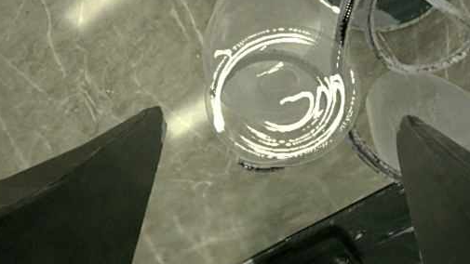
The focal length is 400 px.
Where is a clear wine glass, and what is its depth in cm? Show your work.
Position in the image: (273, 107)
Opposite edges: (205, 87), (340, 45)
Apparent size = √((340 − 205)² + (87 − 45)²) = 141 px
True size ≈ 4.8 cm
Depth = focal length × true size / apparent size = 400 × 4.8 / 141 = 13.6 cm
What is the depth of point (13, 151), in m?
0.440
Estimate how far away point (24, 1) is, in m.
0.374
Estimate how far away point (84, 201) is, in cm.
9.6
